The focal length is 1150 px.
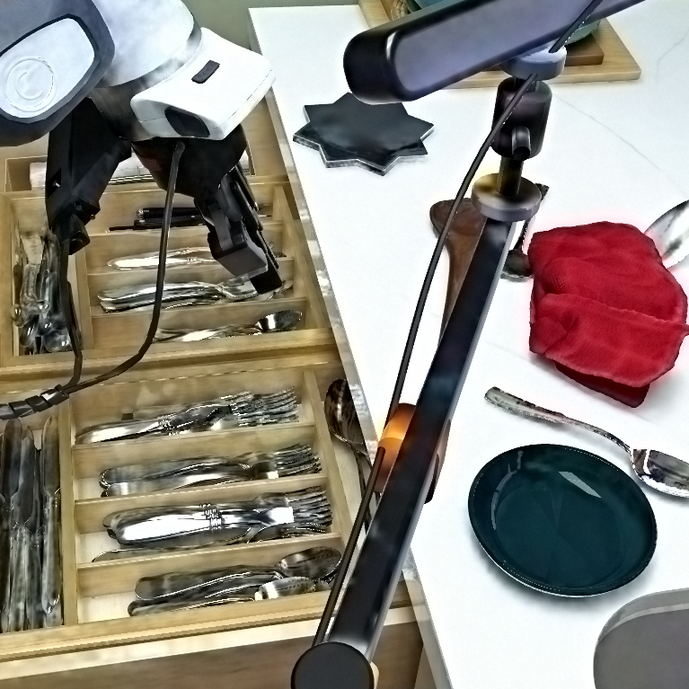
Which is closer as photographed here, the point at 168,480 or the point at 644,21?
the point at 168,480

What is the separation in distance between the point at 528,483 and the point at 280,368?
35.6 centimetres

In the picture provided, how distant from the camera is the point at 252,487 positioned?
1012mm

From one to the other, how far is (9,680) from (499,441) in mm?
389

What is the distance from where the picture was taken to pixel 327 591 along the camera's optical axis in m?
0.916

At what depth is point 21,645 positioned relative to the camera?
2.847ft

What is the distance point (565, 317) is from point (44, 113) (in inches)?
17.08

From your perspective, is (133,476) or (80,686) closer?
(80,686)

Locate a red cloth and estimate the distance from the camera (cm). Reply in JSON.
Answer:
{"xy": [622, 347], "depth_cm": 87.6}

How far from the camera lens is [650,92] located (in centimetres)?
126.6

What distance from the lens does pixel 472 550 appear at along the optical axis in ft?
2.565

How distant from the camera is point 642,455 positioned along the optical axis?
0.846 metres

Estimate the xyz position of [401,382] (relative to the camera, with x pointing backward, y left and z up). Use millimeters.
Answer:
(-449, -22, -15)

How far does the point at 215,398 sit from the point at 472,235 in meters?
0.295

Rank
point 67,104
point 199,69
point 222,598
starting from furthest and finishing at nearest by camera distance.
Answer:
point 222,598 → point 199,69 → point 67,104

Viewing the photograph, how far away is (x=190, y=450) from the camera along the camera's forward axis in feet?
3.479

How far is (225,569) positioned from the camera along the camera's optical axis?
953mm

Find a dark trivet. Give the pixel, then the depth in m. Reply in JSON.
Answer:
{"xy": [360, 143], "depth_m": 1.134}

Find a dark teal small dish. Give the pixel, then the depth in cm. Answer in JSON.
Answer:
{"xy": [525, 515], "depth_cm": 79.7}

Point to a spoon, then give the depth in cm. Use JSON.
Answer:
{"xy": [312, 566], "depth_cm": 96.9}

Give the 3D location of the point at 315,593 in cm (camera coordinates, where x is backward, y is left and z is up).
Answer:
(-91.5, 2.3, -19.9)
